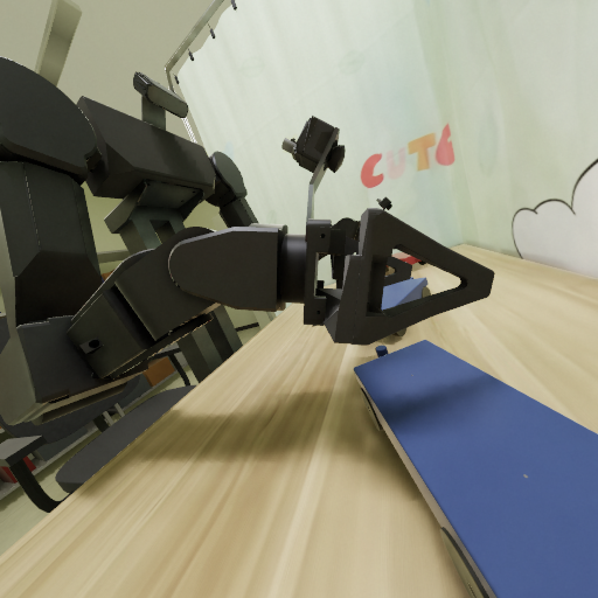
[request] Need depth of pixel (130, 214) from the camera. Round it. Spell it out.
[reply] eighteen inches
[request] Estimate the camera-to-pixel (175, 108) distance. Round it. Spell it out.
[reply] seventeen inches
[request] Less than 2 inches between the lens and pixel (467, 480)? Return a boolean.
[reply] false
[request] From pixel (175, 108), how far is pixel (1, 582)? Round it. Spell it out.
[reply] twenty-seven inches
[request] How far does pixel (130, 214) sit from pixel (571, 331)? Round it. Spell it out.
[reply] twenty-eight inches
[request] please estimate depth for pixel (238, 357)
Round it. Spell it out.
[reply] eighteen inches
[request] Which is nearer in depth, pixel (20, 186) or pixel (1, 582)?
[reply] pixel (1, 582)
